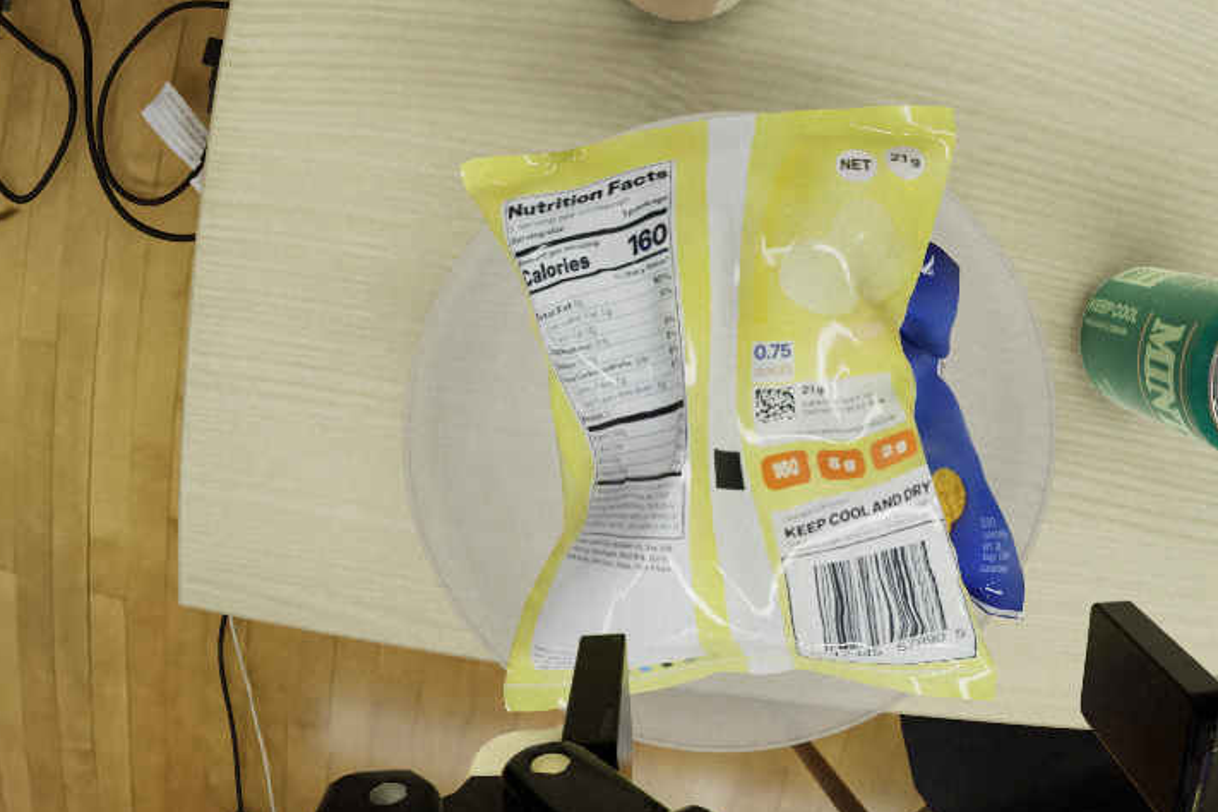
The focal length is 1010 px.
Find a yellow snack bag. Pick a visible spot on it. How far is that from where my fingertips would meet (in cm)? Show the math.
Where the fingertips would meet: at (853, 652), depth ≈ 16.9 cm
Yellow snack bag: at (732, 429), depth ≈ 24.1 cm
Ahead = object depth - fingertip depth = 24.1 - 16.9 = 7.2 cm
Right of the fingertips ≈ -1.7 cm
Down from the fingertips ≈ -4.0 cm
Straight-line distance = sqrt(ahead^2 + right^2 + down^2) = sqrt(7.2^2 + (-1.7)^2 + (-4.0)^2) = 8.4 cm
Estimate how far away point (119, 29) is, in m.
0.963
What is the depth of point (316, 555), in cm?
38.9
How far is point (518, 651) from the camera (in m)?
0.260
